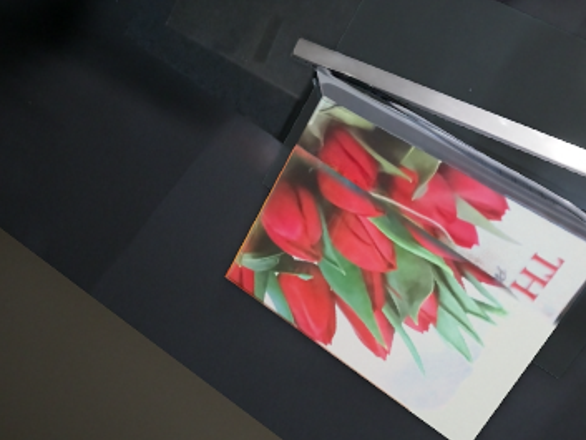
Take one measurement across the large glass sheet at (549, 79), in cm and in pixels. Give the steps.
True size ~ 13.1 cm
Edge pixels: (529, 127), (569, 33)
Apparent size = sqrt((569 - 529)**2 + (127 - 33)**2) = 102 px
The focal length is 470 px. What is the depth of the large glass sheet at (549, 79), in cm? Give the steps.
Depth = focal length * true size / apparent size = 470 * 13.1 / 102 = 60.4 cm
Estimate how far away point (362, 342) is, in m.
0.709
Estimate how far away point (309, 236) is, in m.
0.734
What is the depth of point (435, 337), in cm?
67.1
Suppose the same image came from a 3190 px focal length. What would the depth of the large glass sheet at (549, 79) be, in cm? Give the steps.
Depth = focal length * true size / apparent size = 3190 * 13.1 / 102 = 409.7 cm
